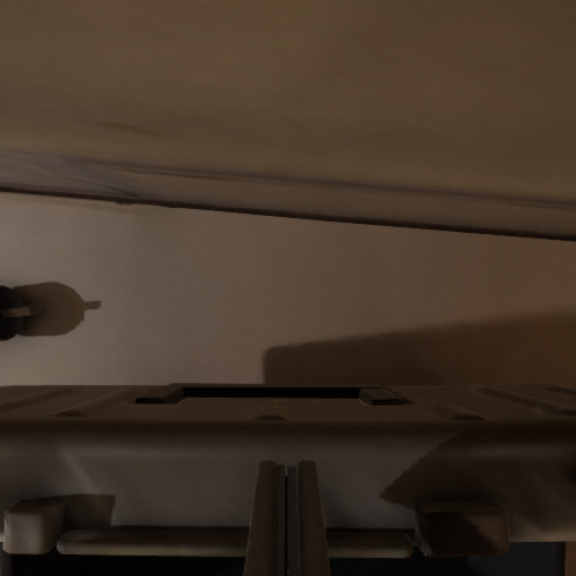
What is the depth value of pixel [393, 405] in mm? About 215mm.
What is the depth value of pixel [450, 148] in mm? About 177mm.
What is the depth value of pixel [565, 515] in mm? About 155mm.
What is the depth value of pixel [177, 276] in mm? About 389mm.
What is the depth value of pixel [390, 502] in mm? About 155mm.
What is the depth value of pixel [166, 283] in mm? About 389mm.
What's the camera's distance to pixel [291, 309] in mm? 391mm or so.
